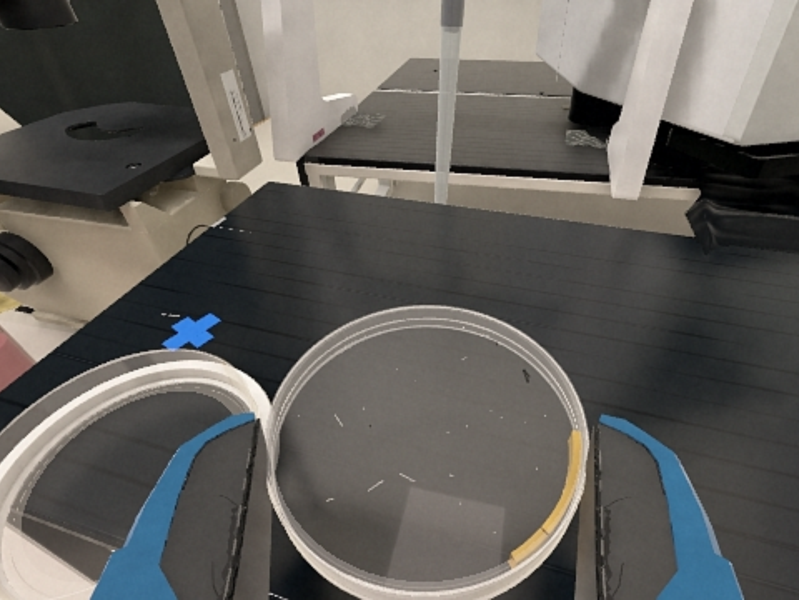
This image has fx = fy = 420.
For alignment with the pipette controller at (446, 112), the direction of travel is right.
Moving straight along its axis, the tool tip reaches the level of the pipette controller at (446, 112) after 23.6 centimetres.
